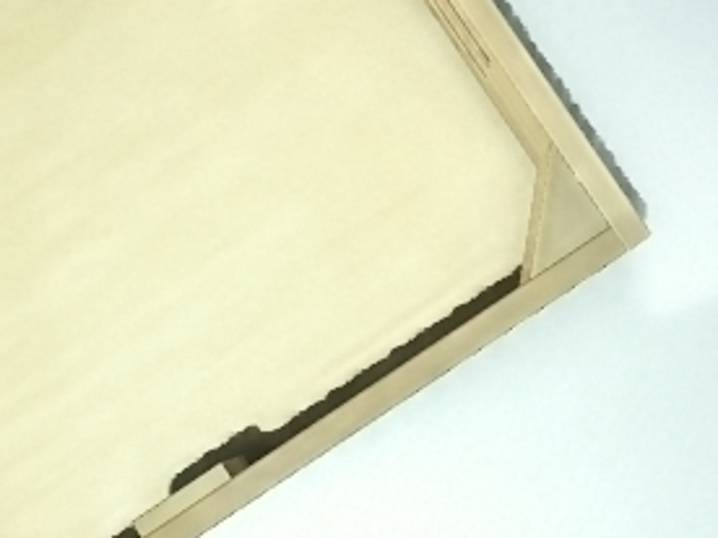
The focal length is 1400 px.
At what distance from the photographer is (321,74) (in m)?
0.450

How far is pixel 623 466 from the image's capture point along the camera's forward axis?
1.442 ft

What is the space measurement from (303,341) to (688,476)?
129mm

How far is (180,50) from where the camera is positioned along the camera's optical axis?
452 mm

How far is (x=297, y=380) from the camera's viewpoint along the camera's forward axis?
44.1 centimetres

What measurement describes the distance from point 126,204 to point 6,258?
0.042 m

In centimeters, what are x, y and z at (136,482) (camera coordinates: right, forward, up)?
(-7.0, 44.0, -6.8)

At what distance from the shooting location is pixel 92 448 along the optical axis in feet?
1.449

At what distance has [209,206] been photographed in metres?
0.447

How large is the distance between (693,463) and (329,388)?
117mm

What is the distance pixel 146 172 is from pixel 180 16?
51 mm

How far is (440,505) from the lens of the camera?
441mm

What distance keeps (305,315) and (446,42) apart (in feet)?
0.321

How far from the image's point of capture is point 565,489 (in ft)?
1.442

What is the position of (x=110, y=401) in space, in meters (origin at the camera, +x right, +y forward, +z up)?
(-0.079, 0.443, -0.042)

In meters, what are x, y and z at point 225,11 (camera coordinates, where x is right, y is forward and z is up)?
(-0.043, 0.453, 0.082)

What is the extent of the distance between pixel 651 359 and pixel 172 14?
189mm

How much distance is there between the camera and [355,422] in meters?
0.391
